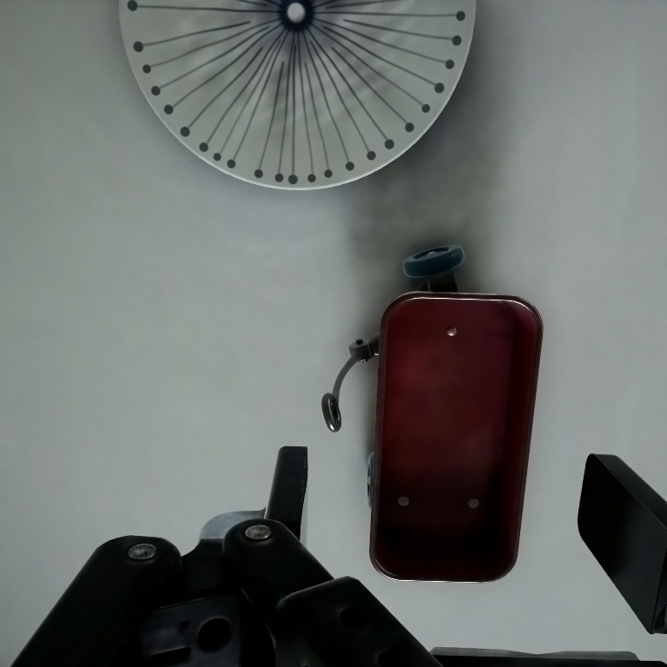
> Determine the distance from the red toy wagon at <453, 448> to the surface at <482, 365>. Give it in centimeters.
Around 3.2 centimeters.
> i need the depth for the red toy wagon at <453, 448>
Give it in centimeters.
Around 23.0 centimeters.
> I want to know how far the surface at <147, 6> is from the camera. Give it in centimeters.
Around 18.7 centimeters.
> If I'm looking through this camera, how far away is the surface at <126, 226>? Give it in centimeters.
Around 23.5 centimeters.
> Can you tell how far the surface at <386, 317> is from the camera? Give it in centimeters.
Around 20.0 centimeters.
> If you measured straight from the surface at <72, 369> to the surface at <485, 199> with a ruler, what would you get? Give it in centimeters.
Around 16.5 centimeters.
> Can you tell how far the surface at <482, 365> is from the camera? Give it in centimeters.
Around 22.2 centimeters.
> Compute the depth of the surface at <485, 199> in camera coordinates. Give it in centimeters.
Around 23.3 centimeters.
